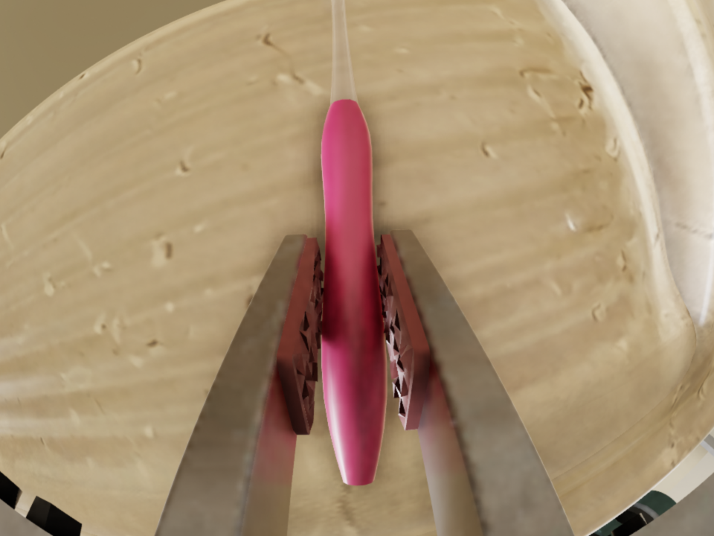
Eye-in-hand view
Query: What's the camera-distance offset of the spot at (597, 48) beyond the pink toothbrush at pixel (354, 307)? (in m)
Result: Approximately 0.028m.
Query: Depth to the spot at (447, 101), please. (in m)
Result: Approximately 0.095m.
Query: Depth to the spot at (604, 489), please. (in m)
Result: Approximately 0.071m.
Query: What's the z-distance of the spot at (474, 47) from the camera? (in m)
Result: Approximately 0.095m.
